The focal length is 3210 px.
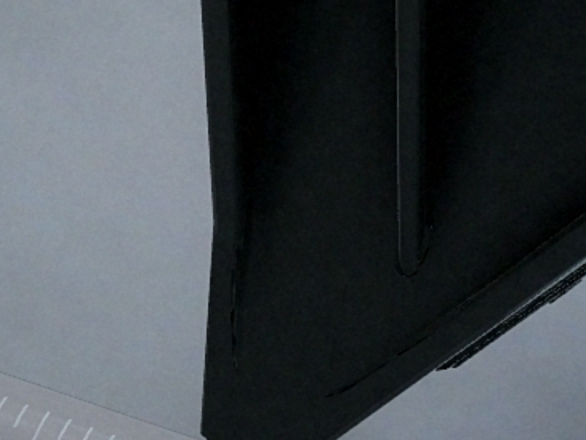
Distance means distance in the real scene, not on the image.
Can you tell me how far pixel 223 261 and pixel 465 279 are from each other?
0.096 feet

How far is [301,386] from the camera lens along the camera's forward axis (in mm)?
364

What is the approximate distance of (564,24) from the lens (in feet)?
1.11

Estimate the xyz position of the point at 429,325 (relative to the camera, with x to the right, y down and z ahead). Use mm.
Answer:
(15, 12, 354)

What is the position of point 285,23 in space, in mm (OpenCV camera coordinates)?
(-1, -22, 354)

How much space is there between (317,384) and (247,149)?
2.8 centimetres

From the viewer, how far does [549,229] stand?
345 millimetres

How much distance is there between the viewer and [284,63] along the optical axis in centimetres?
35.5

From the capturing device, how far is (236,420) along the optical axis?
14.59 inches

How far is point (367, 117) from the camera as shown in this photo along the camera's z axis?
35.2 centimetres

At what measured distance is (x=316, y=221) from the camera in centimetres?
35.8

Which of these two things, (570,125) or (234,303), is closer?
(570,125)

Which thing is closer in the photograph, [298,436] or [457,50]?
[457,50]

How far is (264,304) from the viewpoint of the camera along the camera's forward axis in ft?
1.20

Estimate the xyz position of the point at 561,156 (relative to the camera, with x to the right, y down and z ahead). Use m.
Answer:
(0.029, -0.007, 0.342)

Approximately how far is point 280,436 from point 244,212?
0.03 metres

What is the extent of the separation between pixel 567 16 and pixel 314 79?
0.03 m

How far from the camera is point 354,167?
0.35 meters

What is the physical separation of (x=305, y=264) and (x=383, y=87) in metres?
0.02
